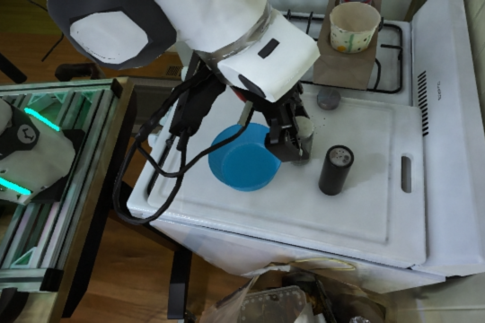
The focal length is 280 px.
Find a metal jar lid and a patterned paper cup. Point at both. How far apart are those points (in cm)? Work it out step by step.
Metal jar lid: at (329, 100), depth ≈ 52.8 cm
Patterned paper cup: at (361, 21), depth ≈ 53.8 cm
Gap in the image plane ≈ 16.8 cm
Depth gap = 53.8 - 52.8 = 1.0 cm
Total distance = √(gap in the image plane² + depth gap²) = √(16.8² + 1.0²) = 16.8 cm
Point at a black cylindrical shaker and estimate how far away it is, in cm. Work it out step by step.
Pixel: (336, 167)
Edge pixels: (322, 165), (348, 174)
Size in pixels = √((348 - 322)² + (174 - 165)²) = 28 px
Actual size ≈ 3.8 cm
Depth = focal length · actual size / size in pixels = 280 · 3.8 / 28 = 38.0 cm
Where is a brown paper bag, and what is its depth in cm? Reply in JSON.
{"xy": [358, 300], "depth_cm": 55.8}
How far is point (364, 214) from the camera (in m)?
0.434
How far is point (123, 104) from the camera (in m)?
0.748
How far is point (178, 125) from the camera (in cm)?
30.4
